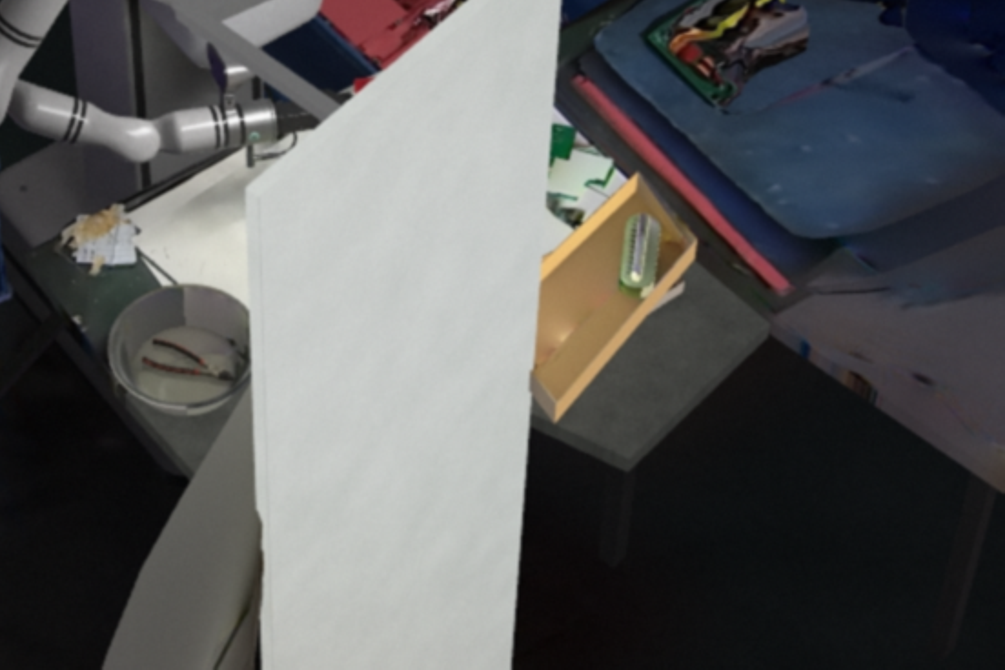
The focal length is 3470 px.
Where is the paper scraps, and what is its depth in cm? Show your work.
Location: (84, 239)
Endpoints: (54, 246), (134, 246)
Size in the image = 134 - 54 = 80 px
Real size ≈ 10.6 cm
Depth = focal length × real size / size in the image = 3470 × 10.6 / 80 = 459.8 cm
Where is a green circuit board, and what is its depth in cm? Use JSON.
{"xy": [705, 35], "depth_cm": 482.5}
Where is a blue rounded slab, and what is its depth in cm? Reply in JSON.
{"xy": [907, 115], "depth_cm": 478.3}
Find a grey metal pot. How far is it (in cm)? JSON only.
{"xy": [166, 392], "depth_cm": 447.5}
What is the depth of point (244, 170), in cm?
470.0
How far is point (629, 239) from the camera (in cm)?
450.7
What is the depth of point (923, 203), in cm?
469.1
